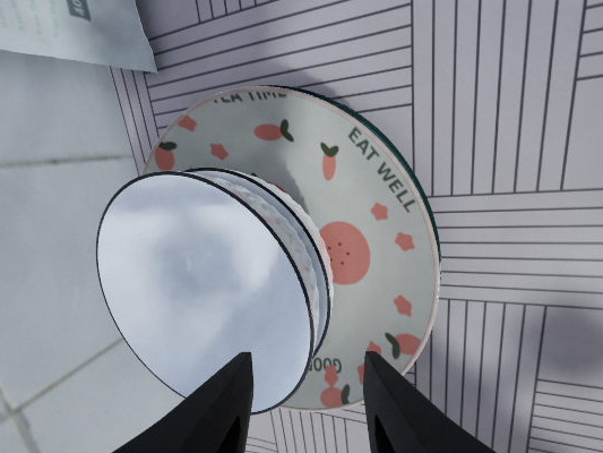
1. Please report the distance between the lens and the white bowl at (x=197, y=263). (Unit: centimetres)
17.7
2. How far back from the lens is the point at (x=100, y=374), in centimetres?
23.2
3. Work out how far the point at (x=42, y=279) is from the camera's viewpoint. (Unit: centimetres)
20.1
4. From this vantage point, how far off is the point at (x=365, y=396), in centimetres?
7.7
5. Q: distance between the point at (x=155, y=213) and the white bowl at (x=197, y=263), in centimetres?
4.1
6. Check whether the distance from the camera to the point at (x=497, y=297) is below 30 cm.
yes
